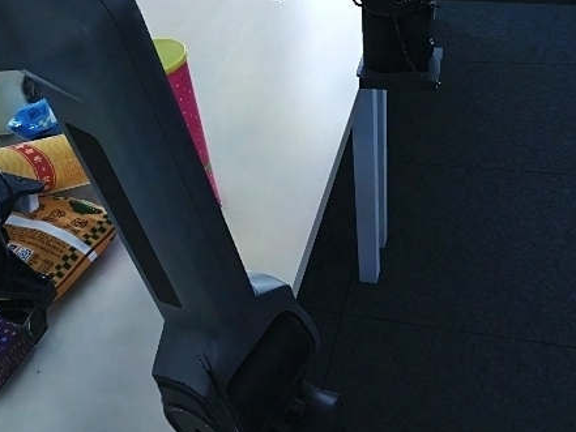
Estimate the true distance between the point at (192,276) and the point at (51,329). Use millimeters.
397mm

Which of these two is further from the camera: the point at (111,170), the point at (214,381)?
the point at (214,381)

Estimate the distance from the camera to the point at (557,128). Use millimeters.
2012mm

